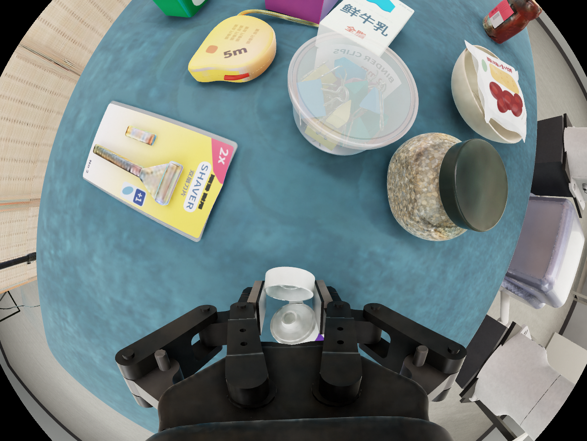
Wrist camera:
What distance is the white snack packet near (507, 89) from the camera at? 12.7 centimetres
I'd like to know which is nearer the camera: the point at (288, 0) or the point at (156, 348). The point at (156, 348)
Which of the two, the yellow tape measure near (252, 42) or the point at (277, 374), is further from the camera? The yellow tape measure near (252, 42)
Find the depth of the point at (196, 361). 8.3 centimetres
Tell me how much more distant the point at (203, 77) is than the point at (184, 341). 9.7 centimetres
